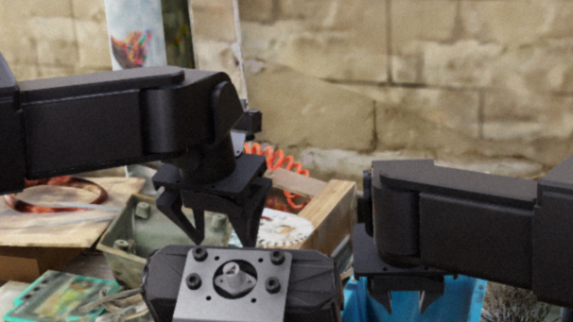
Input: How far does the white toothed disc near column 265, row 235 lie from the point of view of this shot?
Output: About 115.1 cm
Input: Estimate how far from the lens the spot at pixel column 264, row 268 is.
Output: About 42.5 cm
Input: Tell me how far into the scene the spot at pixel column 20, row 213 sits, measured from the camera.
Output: About 140.2 cm
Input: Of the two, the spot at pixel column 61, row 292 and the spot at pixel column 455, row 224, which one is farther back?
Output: The spot at pixel column 61, row 292
